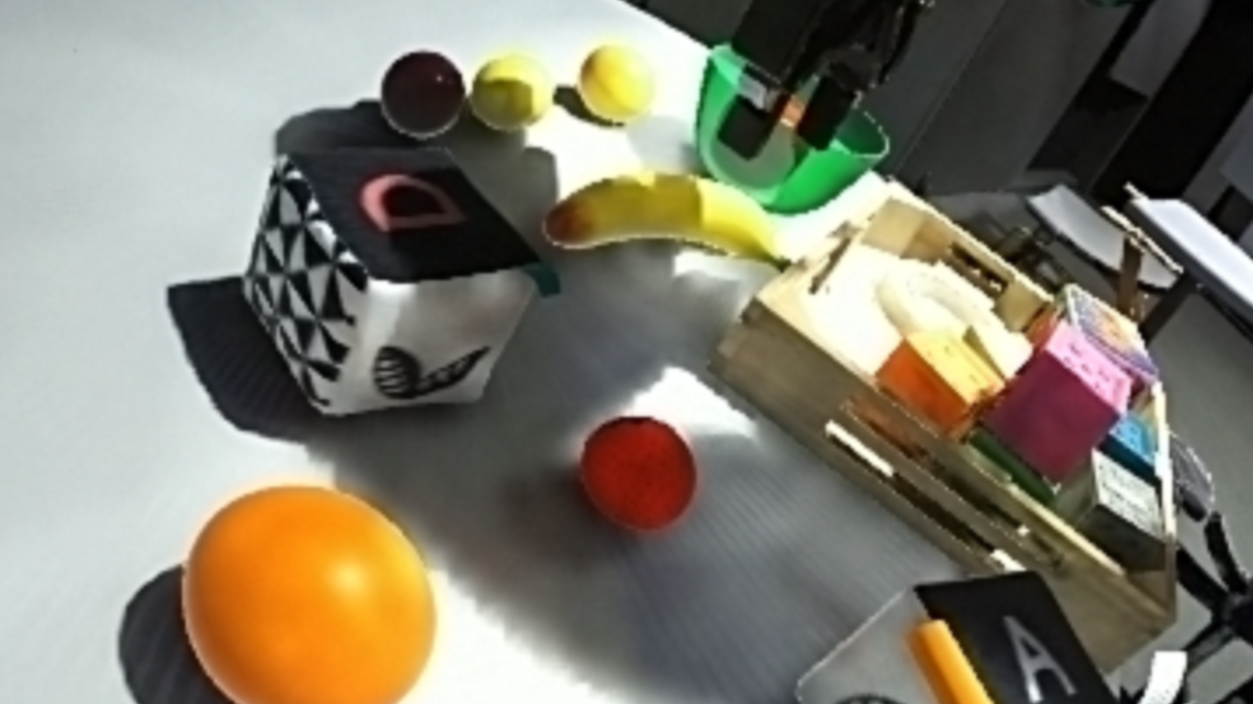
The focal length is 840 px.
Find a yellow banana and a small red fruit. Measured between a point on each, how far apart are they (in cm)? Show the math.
Yellow banana: pixel (694, 211), depth ~ 50.7 cm
Small red fruit: pixel (617, 467), depth ~ 30.3 cm
Gap in the image plane ~ 10.6 cm
Depth gap = 50.7 - 30.3 = 20.4 cm
Total distance = sqrt(gap in the image plane**2 + depth gap**2) = sqrt(10.6**2 + 20.4**2) = 23.0 cm
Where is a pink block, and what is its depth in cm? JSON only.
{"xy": [1086, 387], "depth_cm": 35.7}
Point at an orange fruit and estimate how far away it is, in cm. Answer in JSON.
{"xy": [351, 590], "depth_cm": 17.8}
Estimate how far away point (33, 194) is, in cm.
30.3
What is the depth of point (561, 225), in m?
0.438
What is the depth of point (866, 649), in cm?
25.7
